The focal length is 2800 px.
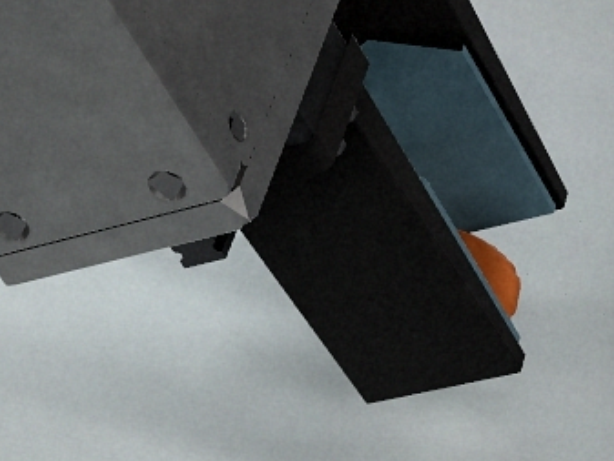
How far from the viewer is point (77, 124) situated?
383mm

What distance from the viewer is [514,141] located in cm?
49.0

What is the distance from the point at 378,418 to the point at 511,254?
0.05 meters

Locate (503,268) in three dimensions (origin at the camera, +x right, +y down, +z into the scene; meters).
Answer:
(0.035, 0.007, 0.494)

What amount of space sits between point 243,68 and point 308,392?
0.502ft

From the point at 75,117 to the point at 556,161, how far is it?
8.73 inches

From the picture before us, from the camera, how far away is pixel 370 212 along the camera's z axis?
0.45 m

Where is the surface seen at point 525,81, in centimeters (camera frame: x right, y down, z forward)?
(4.8, -3.2, 60.9)

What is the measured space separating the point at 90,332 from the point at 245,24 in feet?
0.55

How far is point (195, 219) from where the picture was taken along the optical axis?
390mm

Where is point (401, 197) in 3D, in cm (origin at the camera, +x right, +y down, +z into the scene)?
(1.5, -0.5, 44.6)

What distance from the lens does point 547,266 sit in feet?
1.84

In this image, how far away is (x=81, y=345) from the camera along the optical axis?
55.1 centimetres

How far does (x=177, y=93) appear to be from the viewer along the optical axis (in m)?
0.38

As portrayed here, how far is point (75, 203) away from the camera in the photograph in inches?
15.49

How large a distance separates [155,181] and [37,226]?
0.071 feet

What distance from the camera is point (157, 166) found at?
385 millimetres

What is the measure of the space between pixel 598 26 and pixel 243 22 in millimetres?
238
